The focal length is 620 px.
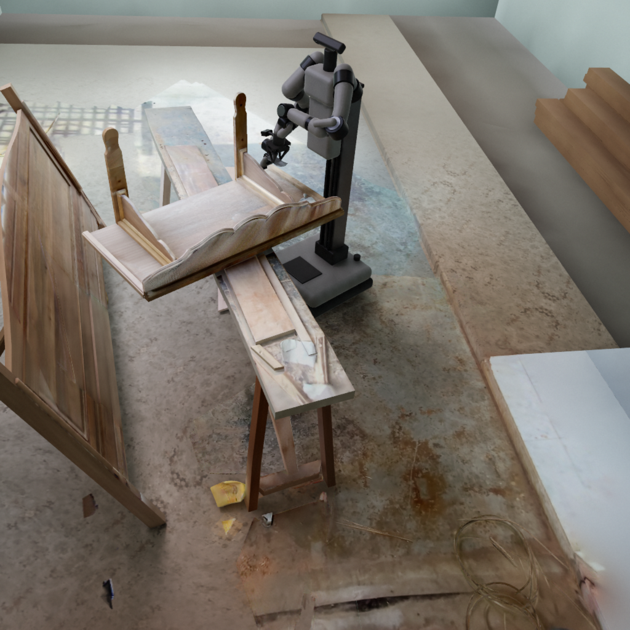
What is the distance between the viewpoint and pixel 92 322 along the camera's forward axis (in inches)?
109.40

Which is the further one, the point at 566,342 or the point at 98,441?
the point at 566,342

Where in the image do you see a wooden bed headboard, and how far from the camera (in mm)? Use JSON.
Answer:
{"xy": [43, 234], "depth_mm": 2663}

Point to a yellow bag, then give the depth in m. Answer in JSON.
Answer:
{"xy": [235, 491], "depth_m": 2.610}

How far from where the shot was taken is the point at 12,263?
2.221 m

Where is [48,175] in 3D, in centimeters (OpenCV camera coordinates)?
(-133.2, -69.8, 310.2)

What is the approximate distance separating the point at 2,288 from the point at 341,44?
1684 millimetres

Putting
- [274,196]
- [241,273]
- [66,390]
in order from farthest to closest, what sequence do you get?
[274,196], [241,273], [66,390]

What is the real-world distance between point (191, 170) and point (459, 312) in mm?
1674

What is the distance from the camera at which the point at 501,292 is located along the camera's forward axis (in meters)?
3.680

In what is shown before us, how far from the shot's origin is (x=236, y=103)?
2.765 m

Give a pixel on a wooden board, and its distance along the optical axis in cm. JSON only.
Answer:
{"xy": [254, 290], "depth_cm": 243.9}

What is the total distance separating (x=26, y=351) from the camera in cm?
201.4

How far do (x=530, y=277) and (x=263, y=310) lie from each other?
6.917 feet

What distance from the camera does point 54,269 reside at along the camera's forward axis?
2610 millimetres

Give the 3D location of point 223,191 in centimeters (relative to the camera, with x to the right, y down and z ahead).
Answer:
(-43.3, -58.5, 293.9)

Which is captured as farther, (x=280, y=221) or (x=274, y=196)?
(x=274, y=196)

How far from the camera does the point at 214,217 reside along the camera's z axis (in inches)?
109.27

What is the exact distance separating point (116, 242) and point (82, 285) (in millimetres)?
428

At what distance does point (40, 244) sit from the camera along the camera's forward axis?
8.441ft
